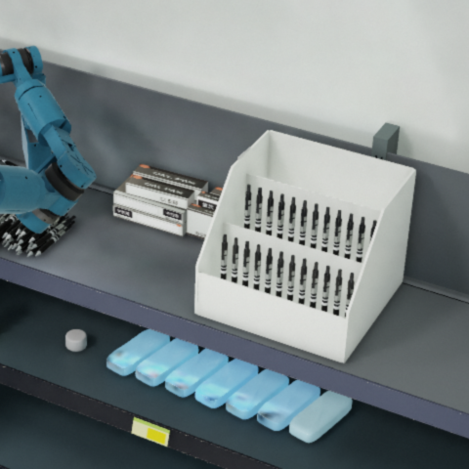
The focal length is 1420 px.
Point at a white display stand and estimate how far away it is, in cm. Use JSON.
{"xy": [319, 248], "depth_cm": 260.6}
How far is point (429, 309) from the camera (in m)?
2.60
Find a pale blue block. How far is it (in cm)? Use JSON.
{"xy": [338, 407], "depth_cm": 274.6}
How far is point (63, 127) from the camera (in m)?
2.60
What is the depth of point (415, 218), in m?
2.62
